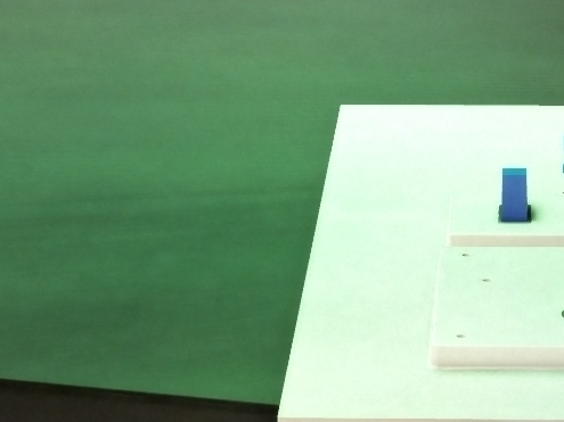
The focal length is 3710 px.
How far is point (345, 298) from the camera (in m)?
1.324
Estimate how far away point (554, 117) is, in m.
1.554
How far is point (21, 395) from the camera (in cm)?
126.8
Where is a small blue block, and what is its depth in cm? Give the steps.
Position in the image: (513, 181)
Edges: (514, 168), (514, 221)
Apparent size = 221 - 168 = 53 px
Actual size ≈ 2.1 cm
Depth = focal length × actual size / apparent size = 3710 × 2.1 / 53 = 147.0 cm
